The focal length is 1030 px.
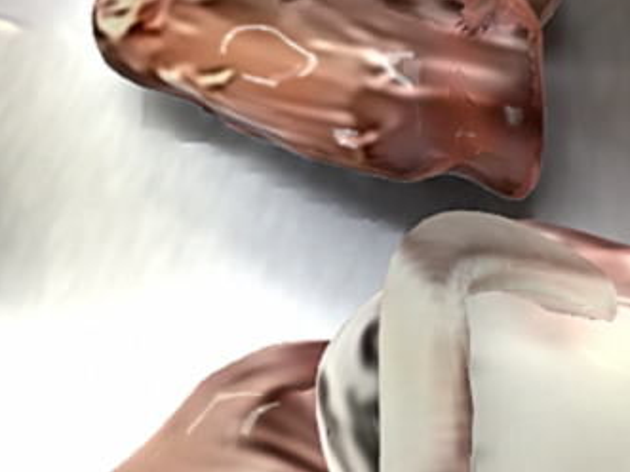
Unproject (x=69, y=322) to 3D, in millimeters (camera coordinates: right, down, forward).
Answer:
(-79, 28, 343)

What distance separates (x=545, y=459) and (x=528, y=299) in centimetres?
2.9

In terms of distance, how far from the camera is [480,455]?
0.134 metres

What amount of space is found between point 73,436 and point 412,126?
14.1 cm

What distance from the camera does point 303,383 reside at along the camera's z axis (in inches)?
7.10

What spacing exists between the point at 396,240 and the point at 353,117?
50mm

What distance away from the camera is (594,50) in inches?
14.54

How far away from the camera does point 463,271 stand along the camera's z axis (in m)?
0.125

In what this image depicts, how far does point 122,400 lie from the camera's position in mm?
329

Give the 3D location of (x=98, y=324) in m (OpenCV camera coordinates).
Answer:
(-0.070, 0.029, 0.342)

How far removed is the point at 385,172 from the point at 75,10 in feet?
0.528

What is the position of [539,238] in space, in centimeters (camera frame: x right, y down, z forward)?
(3.2, 0.0, 14.4)

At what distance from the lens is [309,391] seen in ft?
0.566

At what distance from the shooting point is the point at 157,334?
0.338 m

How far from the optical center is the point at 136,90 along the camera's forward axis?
0.382 meters

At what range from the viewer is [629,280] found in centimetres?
18.1
